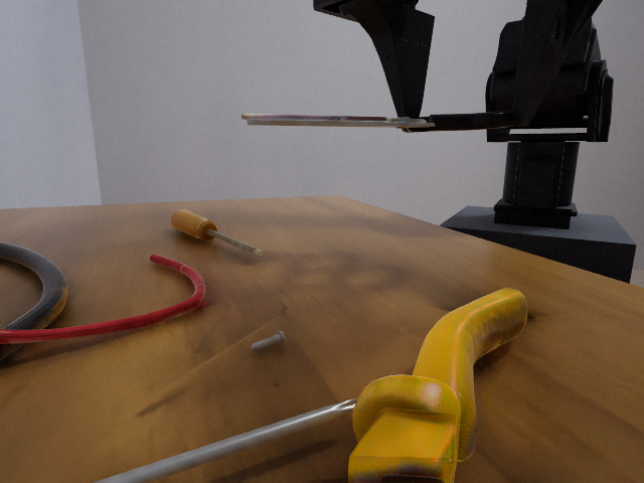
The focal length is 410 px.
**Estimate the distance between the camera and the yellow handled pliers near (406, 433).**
Approximately 7.0 centimetres

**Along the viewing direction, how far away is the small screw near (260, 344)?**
Approximately 13.6 centimetres

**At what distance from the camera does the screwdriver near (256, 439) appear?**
Approximately 8.4 centimetres

